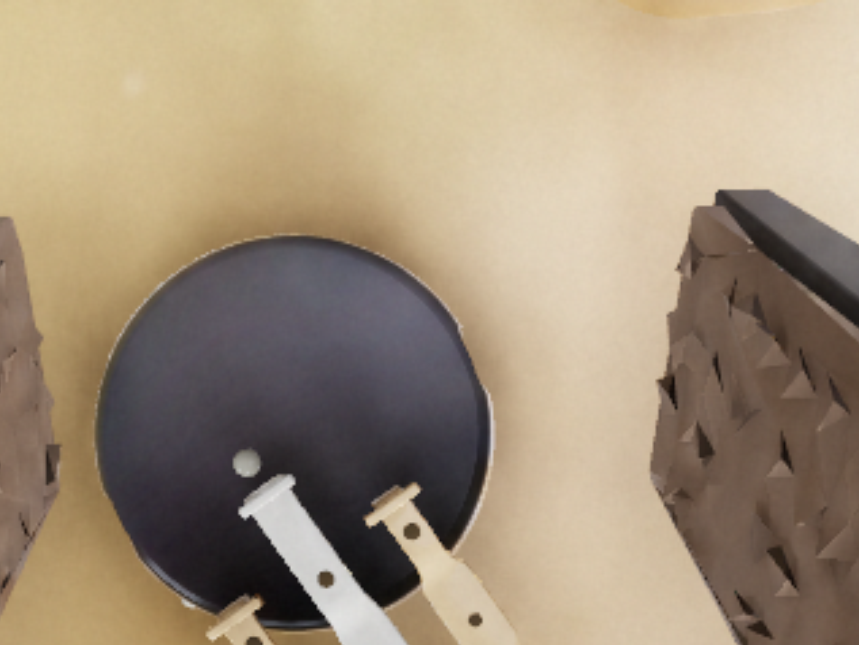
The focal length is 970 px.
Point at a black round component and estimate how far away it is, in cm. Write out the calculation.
Pixel: (223, 407)
Edge pixels: (181, 600), (471, 360)
Apparent size = sqrt((471 - 181)**2 + (600 - 360)**2) = 376 px
Real size ~ 3.4 cm
Distance from the camera = focal length * real size / apparent size = 970 * 3.4 / 376 = 8.8 cm
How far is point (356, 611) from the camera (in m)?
0.086
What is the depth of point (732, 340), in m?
0.067
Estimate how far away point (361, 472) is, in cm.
8.9
